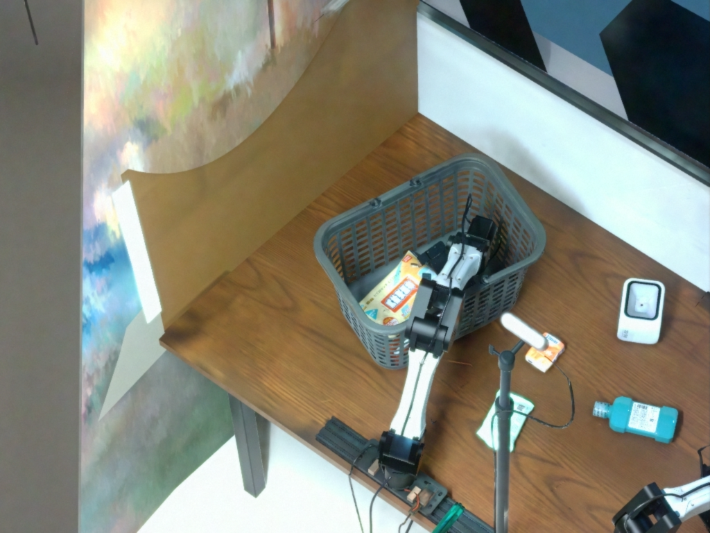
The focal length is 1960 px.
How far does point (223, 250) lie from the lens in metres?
4.252

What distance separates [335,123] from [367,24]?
268mm

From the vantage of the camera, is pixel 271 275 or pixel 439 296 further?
pixel 271 275

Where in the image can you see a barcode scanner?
(632,313)

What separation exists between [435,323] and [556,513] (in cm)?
51.7

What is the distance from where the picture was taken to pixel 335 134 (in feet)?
14.151

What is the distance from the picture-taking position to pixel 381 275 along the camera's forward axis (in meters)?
4.296

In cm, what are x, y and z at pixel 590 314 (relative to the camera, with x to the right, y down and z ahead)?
(51.2, 10.5, 426.7)

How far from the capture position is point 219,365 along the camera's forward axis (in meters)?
4.224

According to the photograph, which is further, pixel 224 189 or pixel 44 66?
pixel 224 189

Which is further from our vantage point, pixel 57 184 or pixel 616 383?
pixel 616 383

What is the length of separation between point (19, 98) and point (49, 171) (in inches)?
4.52

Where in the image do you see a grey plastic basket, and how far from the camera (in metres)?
(490, 286), 4.051 metres

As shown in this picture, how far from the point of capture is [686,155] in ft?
13.260

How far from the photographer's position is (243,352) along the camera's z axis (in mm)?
4238

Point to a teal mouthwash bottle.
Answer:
(651, 420)

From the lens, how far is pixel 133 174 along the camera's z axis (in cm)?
377.7

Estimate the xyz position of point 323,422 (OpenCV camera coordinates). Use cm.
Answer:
(-6.7, 32.9, 414.9)

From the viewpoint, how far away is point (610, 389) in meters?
4.173

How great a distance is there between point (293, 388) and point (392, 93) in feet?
2.334
